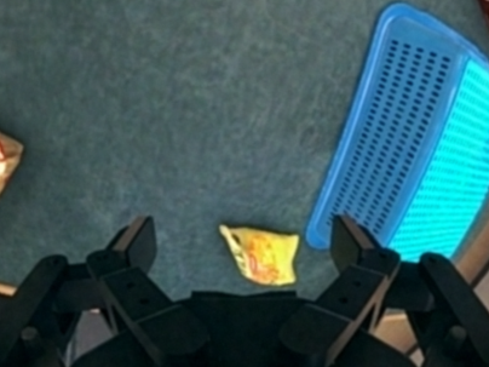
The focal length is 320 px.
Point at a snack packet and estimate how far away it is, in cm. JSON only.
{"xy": [254, 262], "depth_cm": 36.8}
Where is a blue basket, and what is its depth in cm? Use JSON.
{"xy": [439, 222], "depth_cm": 34.9}
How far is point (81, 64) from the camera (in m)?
0.258
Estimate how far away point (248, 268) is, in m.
0.371
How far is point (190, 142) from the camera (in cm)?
32.5
